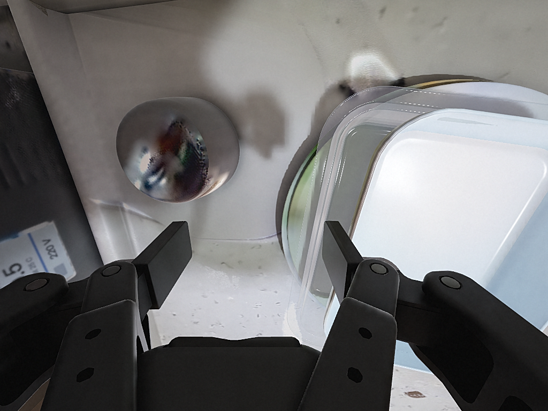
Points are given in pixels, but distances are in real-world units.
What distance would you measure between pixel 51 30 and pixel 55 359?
27.7 centimetres

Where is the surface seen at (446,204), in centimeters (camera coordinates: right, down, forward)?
(13.2, -0.1, 16.9)

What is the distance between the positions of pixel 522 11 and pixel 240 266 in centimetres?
32.3

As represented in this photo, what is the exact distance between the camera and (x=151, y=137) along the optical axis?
0.540 ft

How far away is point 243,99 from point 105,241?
23.5cm

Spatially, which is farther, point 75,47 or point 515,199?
point 75,47

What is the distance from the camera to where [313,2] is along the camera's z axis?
170 mm

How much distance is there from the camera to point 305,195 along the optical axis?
202 millimetres

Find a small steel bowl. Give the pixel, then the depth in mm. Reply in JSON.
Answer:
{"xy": [153, 135], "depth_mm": 164}

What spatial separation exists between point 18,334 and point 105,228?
23.6 cm

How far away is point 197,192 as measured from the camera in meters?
0.18

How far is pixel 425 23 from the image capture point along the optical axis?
165mm

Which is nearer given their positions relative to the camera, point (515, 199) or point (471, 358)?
point (471, 358)

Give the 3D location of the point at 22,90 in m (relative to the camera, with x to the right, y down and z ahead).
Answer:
(-0.233, -0.106, 0.204)

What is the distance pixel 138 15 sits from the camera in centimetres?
19.2

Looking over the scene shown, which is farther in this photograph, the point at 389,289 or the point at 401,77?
the point at 401,77

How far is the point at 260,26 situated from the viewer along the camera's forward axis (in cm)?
18.1

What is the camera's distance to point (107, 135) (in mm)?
238
